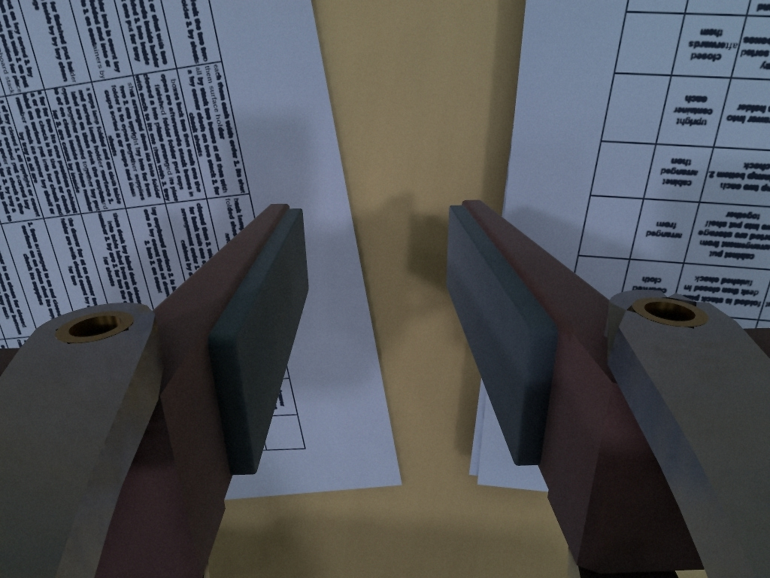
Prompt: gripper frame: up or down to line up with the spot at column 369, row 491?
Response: down

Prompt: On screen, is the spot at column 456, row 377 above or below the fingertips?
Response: below

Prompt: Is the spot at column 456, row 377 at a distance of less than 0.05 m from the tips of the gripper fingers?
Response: no

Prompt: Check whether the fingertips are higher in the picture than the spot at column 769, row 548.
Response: yes

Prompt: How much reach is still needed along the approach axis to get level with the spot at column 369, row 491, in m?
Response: 0.045 m

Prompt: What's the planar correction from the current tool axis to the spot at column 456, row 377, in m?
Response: right: 0.029 m; down: 0.065 m

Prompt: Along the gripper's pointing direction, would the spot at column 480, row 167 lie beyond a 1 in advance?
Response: yes

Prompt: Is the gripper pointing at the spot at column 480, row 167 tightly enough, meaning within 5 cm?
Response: yes

